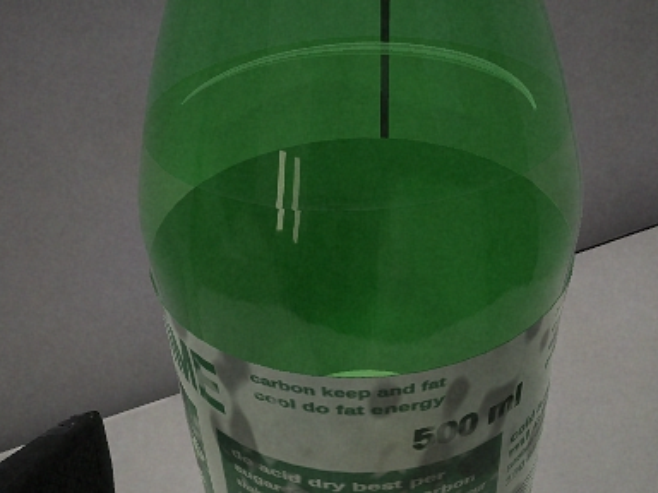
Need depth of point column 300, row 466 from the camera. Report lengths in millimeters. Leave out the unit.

87

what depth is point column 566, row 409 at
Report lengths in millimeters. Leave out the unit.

274

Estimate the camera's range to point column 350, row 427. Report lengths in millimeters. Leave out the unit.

81

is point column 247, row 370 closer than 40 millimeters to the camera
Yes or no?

No

